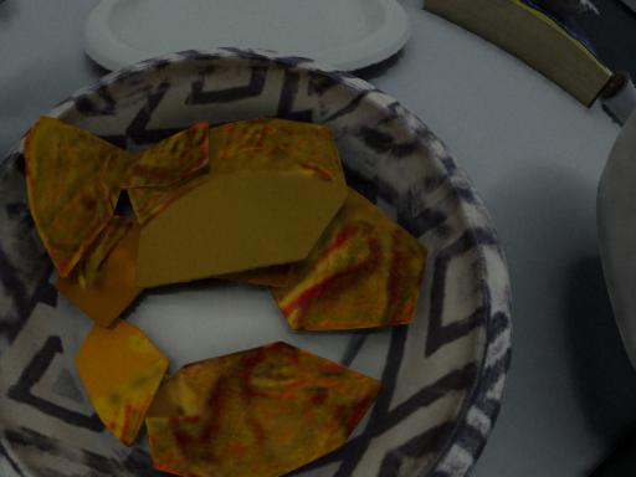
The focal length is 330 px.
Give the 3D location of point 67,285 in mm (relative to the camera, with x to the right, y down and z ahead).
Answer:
(-76, 14, 78)

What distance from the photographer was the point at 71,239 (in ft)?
0.25

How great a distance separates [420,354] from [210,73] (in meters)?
0.10

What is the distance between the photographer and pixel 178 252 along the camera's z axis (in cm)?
8.6

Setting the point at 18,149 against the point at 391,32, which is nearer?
the point at 18,149

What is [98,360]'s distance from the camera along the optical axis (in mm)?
72

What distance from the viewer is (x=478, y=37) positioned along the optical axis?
0.728 feet

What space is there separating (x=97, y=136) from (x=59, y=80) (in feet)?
0.34

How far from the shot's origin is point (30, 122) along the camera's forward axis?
11.4 cm

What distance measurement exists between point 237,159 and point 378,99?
46 millimetres

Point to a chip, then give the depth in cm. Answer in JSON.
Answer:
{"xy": [62, 179], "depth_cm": 7.4}

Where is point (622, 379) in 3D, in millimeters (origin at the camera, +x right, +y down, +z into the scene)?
(151, 70, 101)

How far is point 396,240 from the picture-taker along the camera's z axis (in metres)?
0.09

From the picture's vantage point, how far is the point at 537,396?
94 millimetres

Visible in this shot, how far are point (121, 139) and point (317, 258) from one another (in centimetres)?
7.8

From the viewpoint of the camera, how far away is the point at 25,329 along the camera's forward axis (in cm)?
6.2

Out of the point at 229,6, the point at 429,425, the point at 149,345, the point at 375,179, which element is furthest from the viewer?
the point at 229,6

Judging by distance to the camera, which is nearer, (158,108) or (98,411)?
(98,411)
